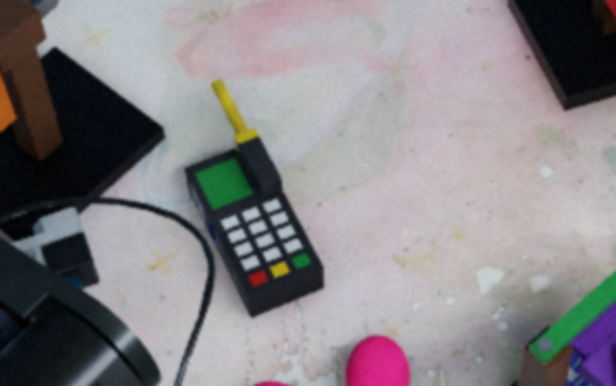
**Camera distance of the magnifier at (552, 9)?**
119.5cm

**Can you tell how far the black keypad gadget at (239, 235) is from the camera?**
107.9cm

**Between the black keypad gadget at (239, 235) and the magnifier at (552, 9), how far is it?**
31.3cm

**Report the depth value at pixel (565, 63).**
116.6cm

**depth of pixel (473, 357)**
105.6cm

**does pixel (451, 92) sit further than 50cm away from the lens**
Yes

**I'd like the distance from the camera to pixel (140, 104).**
118.2cm

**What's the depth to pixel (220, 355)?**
106.3cm

